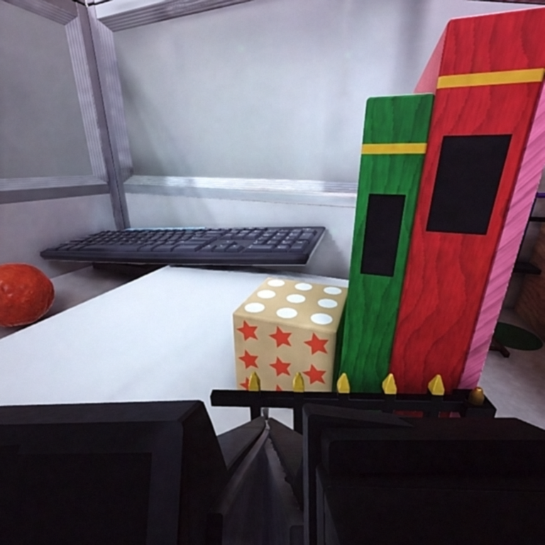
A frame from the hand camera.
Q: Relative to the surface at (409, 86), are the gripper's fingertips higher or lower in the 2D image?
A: The gripper's fingertips are lower in the 2D image.
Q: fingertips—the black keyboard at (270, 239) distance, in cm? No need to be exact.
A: Estimated at 31 centimeters.
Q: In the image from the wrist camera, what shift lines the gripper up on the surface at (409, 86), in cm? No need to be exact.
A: Jog 17 centimeters to the right and 31 centimeters up.
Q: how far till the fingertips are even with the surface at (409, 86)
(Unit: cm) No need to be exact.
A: About 24 centimeters.
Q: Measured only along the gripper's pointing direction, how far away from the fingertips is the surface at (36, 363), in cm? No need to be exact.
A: Still 11 centimeters.
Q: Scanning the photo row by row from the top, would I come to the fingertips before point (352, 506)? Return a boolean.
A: True.
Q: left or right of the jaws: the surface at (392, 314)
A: That's right.
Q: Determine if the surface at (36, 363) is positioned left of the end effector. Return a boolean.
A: true
